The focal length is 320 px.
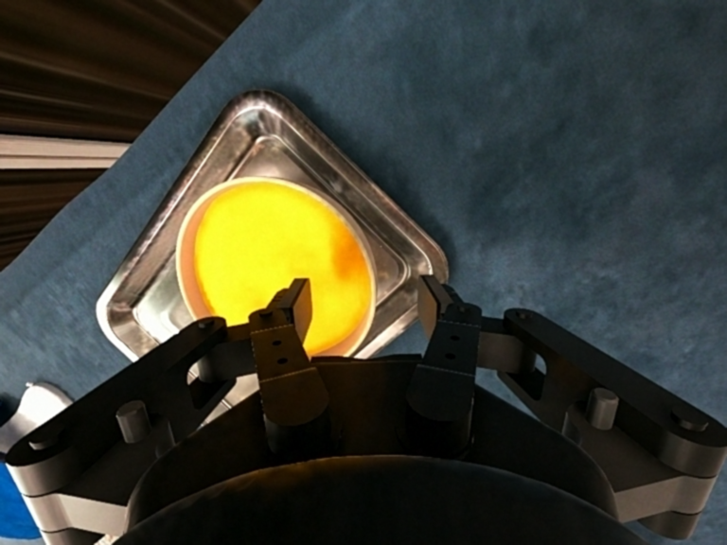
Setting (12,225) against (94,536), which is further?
(12,225)

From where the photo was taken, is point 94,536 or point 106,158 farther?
point 106,158

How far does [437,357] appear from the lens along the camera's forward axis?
0.248ft

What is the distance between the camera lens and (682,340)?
7.64 inches

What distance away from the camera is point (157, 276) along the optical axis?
25.9cm

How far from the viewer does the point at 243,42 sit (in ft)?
0.630

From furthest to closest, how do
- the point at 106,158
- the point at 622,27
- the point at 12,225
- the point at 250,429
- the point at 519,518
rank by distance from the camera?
the point at 12,225 > the point at 106,158 > the point at 622,27 > the point at 250,429 > the point at 519,518

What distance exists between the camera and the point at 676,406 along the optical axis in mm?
63

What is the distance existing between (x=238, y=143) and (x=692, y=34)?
245mm

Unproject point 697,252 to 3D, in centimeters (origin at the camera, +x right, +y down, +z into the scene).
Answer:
(18.7, -1.1, 17.8)

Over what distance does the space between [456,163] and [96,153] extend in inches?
18.14

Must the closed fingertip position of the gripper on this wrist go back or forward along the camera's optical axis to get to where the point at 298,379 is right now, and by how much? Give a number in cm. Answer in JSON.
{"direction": "back", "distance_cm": 9.0}

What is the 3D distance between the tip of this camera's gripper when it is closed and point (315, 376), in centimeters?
9.0

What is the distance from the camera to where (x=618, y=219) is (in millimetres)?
181

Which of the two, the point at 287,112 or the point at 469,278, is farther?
the point at 469,278

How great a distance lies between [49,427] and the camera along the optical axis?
0.063m

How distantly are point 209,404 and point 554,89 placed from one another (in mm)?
215

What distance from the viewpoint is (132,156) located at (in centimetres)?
23.2

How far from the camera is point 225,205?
17.3cm

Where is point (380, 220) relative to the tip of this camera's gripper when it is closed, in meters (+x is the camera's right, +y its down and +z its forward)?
(0.010, -0.044, 0.044)

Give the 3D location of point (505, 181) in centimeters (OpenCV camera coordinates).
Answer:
(8.3, -5.4, 18.7)

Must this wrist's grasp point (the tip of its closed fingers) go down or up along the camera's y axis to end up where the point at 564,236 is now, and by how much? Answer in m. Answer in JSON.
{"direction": "up", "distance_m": 0.034}

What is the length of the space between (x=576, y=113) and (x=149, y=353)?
0.720ft

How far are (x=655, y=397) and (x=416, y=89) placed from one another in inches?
6.94

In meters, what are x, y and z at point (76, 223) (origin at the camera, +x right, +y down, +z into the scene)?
(-0.236, -0.040, 0.262)

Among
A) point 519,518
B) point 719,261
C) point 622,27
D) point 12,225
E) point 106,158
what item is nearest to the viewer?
point 519,518

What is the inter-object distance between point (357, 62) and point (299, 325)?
0.154 metres
